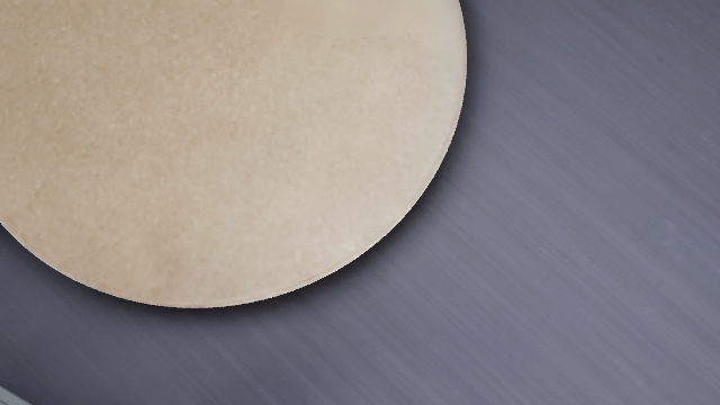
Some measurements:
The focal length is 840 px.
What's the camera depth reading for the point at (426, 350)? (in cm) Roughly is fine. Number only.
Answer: 28
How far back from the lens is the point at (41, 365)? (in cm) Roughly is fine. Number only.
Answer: 28
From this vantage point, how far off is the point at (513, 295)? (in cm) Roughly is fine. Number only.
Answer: 28
